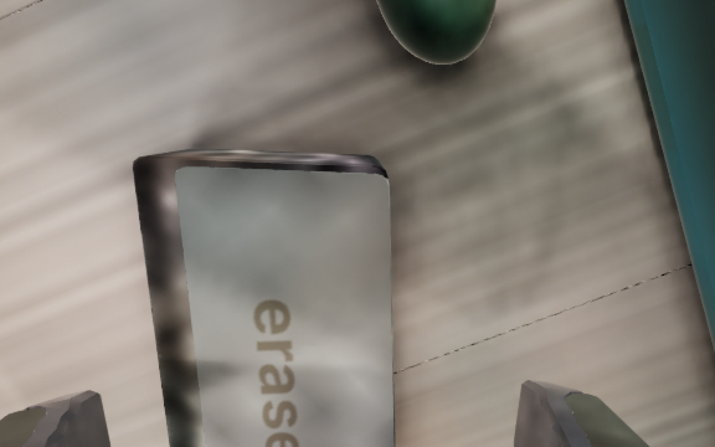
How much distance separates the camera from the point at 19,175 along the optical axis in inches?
4.86

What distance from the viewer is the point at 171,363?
4.05 inches

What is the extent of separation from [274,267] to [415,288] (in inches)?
2.11

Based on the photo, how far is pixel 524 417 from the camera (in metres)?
0.091

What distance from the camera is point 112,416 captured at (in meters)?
0.143

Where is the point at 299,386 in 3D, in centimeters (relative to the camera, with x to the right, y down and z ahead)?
(-1.5, 4.1, 10.5)

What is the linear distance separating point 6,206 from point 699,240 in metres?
0.203

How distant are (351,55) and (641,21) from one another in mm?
75

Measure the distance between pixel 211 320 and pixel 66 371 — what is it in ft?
0.252

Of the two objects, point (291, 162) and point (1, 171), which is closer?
point (291, 162)

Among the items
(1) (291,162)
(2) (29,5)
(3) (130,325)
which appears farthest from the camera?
(3) (130,325)

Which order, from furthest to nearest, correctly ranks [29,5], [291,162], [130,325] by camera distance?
[130,325]
[29,5]
[291,162]

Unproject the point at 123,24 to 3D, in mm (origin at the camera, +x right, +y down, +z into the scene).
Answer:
(-63, -54, 114)

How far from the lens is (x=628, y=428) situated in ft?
0.237

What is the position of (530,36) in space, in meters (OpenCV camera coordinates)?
(0.049, -0.053, 0.116)

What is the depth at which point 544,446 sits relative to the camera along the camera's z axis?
0.079 m

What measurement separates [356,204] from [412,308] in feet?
0.181

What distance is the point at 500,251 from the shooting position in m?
0.131

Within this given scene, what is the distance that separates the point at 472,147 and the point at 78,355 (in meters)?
0.143

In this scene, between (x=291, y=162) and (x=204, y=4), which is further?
(x=204, y=4)

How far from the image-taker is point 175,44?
0.116 metres

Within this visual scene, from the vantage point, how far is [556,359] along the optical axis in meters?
0.140

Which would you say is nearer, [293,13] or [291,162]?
[291,162]
